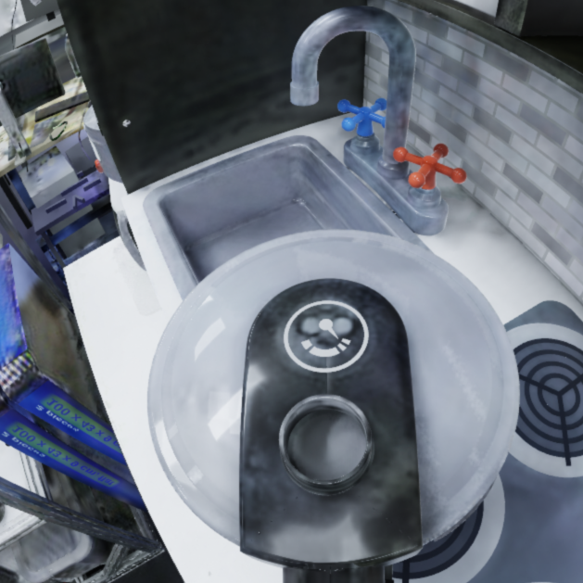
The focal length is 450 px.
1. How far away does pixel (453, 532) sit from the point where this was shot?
21.3 cm
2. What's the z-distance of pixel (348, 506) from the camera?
10.5 cm
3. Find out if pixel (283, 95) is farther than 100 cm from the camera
no
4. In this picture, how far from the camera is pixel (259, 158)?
44.7 cm
